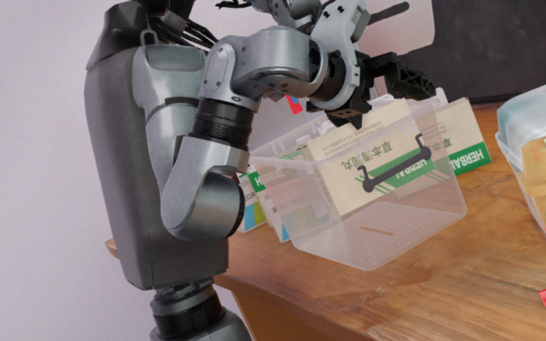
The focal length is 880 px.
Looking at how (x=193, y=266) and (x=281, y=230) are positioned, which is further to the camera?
(x=281, y=230)

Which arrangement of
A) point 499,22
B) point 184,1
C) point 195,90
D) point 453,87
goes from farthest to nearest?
point 453,87 > point 499,22 > point 184,1 > point 195,90

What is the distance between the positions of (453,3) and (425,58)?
0.153 m

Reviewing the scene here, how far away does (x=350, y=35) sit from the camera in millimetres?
872

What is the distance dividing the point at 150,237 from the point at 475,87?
818 millimetres

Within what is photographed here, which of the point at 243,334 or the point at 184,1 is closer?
the point at 243,334

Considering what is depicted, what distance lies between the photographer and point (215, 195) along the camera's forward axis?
0.842 m

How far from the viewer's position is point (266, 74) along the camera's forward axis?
812 millimetres

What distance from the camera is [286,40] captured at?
2.649 feet

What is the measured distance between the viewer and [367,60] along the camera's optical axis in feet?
2.890

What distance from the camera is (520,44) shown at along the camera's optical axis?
149.1 centimetres

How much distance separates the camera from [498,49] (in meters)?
1.538

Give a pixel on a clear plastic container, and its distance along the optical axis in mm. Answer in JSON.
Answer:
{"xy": [409, 191], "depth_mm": 1090}

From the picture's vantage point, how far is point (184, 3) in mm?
1237

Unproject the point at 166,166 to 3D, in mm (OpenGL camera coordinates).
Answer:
(-107, 4, -887)

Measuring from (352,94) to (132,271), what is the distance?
396mm

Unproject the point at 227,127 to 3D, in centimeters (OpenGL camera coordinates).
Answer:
(-4.3, 4.1, -83.4)

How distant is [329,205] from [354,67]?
0.266m
